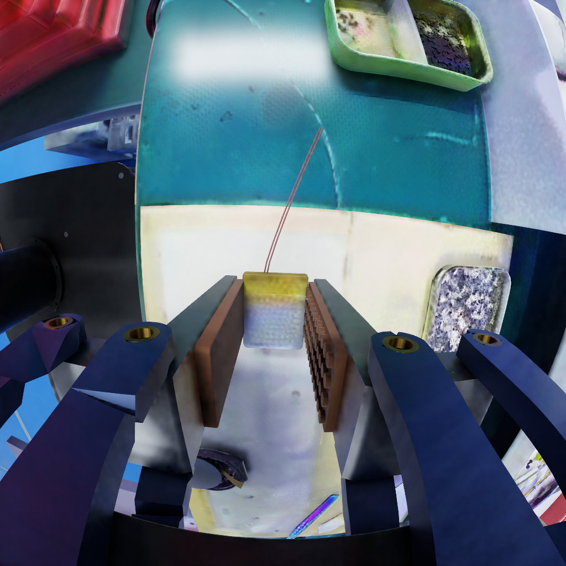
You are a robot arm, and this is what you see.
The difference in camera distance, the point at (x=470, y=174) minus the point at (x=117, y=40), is -0.06 m.
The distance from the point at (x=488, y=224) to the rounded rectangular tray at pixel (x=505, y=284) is 0.04 m.
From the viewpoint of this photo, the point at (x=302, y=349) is 0.15 m away.
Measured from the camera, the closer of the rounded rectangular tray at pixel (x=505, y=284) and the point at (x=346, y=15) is the point at (x=346, y=15).
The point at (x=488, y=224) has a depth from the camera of 0.14 m.
